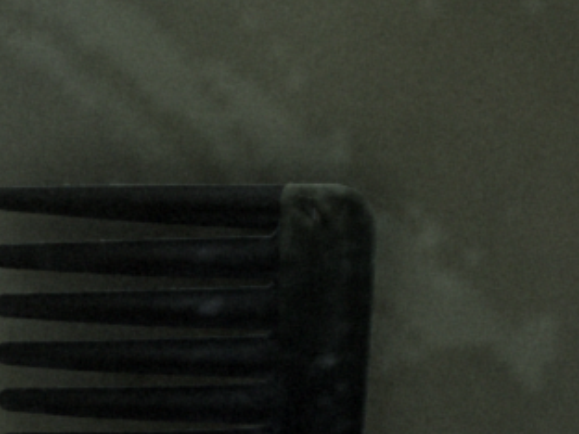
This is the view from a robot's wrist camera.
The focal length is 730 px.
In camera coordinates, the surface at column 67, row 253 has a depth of 0.11 m.
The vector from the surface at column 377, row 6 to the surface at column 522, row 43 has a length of 0.03 m.
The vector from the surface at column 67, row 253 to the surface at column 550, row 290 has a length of 0.10 m.
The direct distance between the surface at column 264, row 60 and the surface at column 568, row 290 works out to 0.08 m.
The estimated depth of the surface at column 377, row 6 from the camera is 0.13 m.
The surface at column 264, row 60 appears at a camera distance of 0.14 m.
